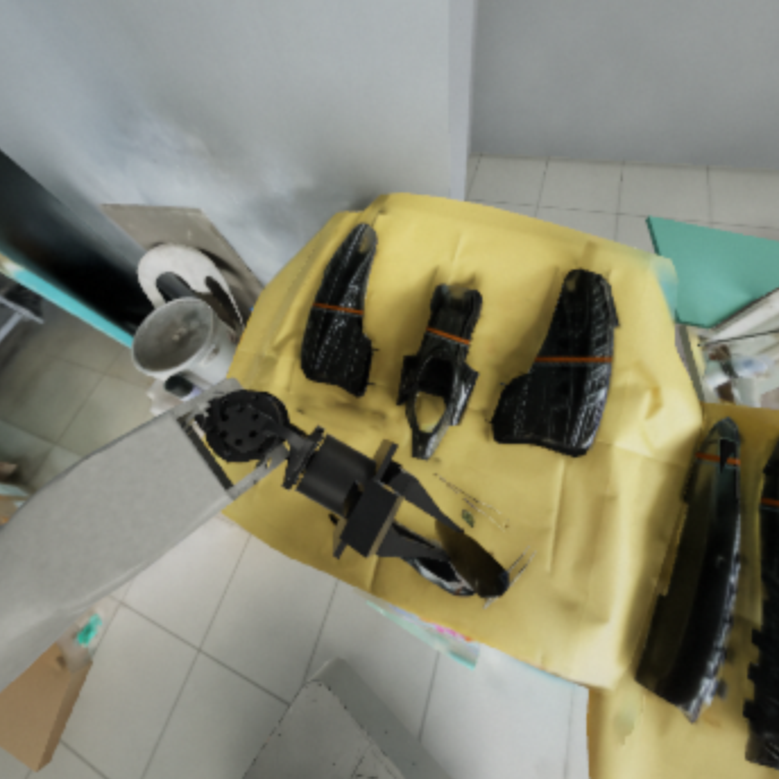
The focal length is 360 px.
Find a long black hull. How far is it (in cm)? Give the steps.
Position in the image: (680, 680)
Opposite edges: (671, 703), (740, 444)
Size in pixels = √((740 − 671)² + (703 − 444)²) = 268 px
Real size ≈ 30.9 cm
Distance = focal length × real size ÷ size in pixels = 360 × 30.9 ÷ 268 = 41.5 cm
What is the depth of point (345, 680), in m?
0.920
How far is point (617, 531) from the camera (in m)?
0.446
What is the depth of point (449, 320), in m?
0.511
